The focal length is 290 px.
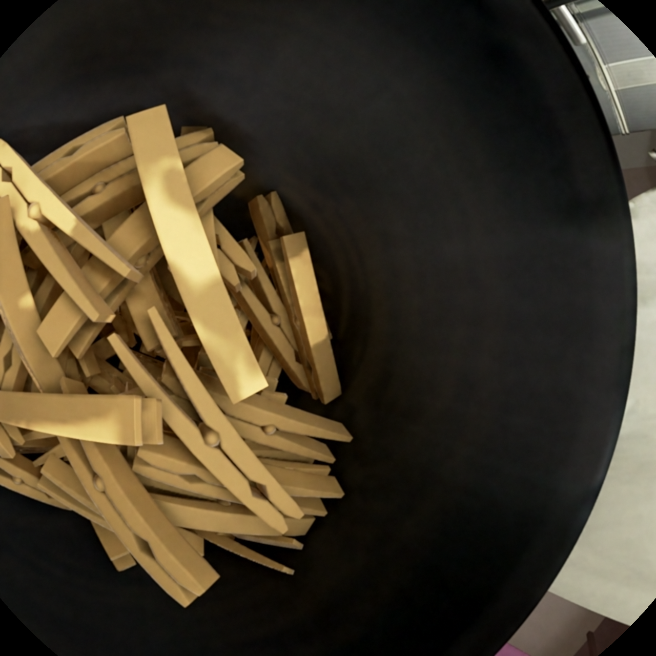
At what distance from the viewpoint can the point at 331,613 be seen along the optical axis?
0.230ft

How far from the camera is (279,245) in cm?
12.3

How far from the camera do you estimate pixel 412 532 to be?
0.274 feet

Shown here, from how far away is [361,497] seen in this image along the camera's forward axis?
10.7cm

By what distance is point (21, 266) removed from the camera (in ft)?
0.155

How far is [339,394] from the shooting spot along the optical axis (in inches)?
5.53

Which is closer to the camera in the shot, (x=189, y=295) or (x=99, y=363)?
(x=189, y=295)

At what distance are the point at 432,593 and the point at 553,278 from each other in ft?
0.335

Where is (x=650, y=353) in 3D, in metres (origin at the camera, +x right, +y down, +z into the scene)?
(0.969, 0.076, 0.488)

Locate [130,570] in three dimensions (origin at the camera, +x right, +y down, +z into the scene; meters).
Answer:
(-0.090, 0.110, 0.078)

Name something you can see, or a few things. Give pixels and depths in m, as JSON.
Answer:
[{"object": "clothespin", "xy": [36, 223], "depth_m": 0.044}]

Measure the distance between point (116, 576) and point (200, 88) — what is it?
19.6 centimetres

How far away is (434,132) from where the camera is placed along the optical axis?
0.062 m

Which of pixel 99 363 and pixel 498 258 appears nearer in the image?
pixel 498 258

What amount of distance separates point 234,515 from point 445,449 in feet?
0.256

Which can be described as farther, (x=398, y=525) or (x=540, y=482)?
(x=398, y=525)

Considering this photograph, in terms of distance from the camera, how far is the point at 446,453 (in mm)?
89

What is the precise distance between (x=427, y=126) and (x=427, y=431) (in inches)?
3.89
